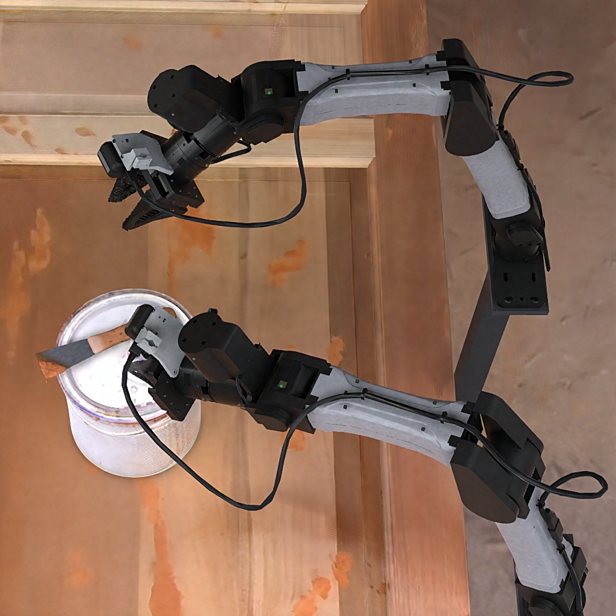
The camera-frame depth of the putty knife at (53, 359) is 1.9 m.
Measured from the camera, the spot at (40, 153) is 2.3 m away.
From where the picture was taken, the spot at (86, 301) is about 2.2 m away.
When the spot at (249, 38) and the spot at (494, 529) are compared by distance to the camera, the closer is the spot at (249, 38).
